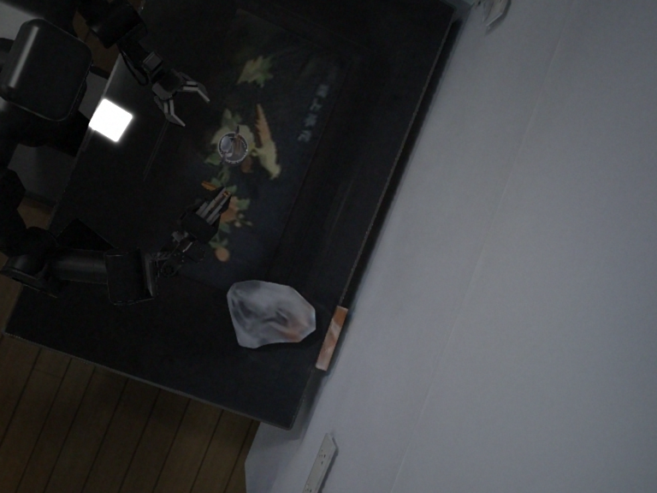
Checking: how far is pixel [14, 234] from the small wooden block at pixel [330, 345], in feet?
2.9
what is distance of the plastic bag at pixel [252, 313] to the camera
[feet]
5.2
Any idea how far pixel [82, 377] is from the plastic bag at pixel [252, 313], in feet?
3.8
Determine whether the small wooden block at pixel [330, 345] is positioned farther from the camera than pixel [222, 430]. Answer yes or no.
No.
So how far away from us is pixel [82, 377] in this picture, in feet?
7.6
